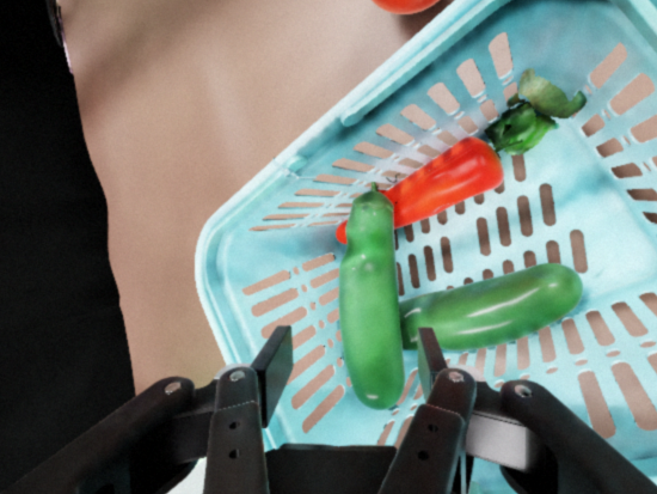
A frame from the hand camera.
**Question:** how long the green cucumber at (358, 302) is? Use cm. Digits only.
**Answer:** 16.1

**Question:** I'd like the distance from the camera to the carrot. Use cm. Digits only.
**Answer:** 22.9

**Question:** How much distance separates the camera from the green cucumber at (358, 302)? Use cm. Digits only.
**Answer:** 23.8

